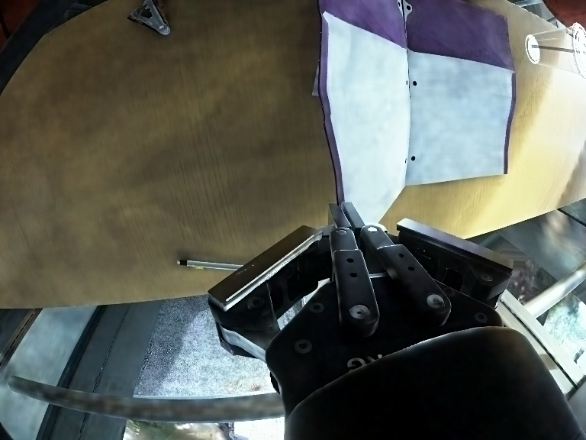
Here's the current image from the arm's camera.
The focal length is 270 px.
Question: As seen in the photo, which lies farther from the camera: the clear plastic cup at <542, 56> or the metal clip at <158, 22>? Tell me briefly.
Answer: It would be the clear plastic cup.

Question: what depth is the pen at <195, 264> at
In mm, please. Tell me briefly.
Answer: I'd say 365 millimeters.

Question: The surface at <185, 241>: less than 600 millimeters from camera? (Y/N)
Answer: Y

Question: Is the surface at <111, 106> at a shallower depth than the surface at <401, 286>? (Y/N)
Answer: N

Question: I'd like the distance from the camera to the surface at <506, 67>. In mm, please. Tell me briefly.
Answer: About 286 millimeters from the camera.

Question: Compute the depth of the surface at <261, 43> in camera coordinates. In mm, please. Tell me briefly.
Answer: About 261 millimeters from the camera.

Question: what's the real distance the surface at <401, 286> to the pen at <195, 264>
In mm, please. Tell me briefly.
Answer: It comes to 334 millimeters.

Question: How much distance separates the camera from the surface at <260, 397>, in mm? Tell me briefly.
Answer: 302 millimeters or so.

